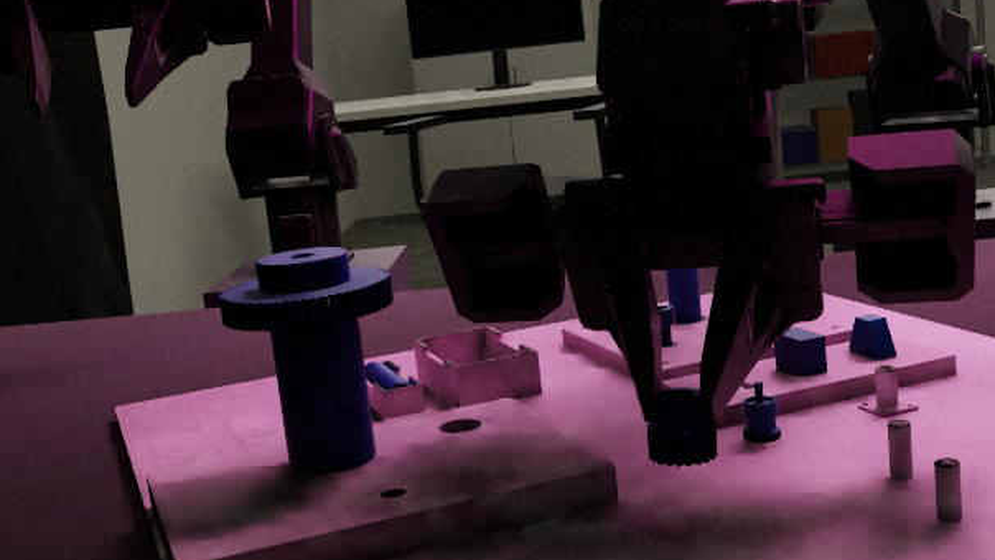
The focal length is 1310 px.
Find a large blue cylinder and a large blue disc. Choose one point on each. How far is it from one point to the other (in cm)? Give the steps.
Large blue cylinder: pixel (325, 420), depth ≈ 47.1 cm
Large blue disc: pixel (313, 295), depth ≈ 45.3 cm
Offset in the image plane ≈ 4.5 cm
Depth offset = 47.1 - 45.3 = 1.8 cm
Total distance = √(offset in the image plane² + depth offset²) = √(4.5² + 1.8²) = 4.8 cm
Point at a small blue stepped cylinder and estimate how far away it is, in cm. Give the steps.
Location: (758, 425)
Edge pixels: (759, 380), (762, 442)
Apparent size = √((762 - 759)² + (442 - 380)²) = 62 px
Actual size ≈ 2.3 cm
Depth = focal length · actual size / apparent size = 1310 · 2.3 / 62 = 48.6 cm
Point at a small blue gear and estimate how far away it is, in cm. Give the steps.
Location: (677, 445)
Edge pixels: (679, 387), (683, 464)
Apparent size = √((683 - 679)² + (464 - 387)²) = 77 px
Actual size ≈ 2.5 cm
Depth = focal length · actual size / apparent size = 1310 · 2.5 / 77 = 42.5 cm
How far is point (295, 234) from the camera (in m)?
1.022
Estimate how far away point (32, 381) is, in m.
0.763
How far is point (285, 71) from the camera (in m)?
1.010
